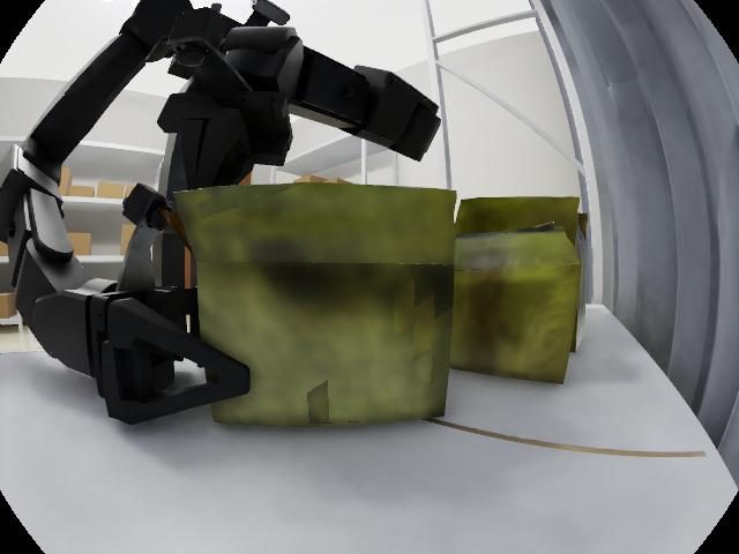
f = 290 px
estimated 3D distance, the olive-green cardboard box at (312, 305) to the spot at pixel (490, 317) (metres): 0.146
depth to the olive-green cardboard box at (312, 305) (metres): 0.138
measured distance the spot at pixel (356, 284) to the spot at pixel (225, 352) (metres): 0.074
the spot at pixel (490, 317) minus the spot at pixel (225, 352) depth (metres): 0.084
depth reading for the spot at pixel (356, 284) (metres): 0.140
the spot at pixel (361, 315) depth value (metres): 0.140
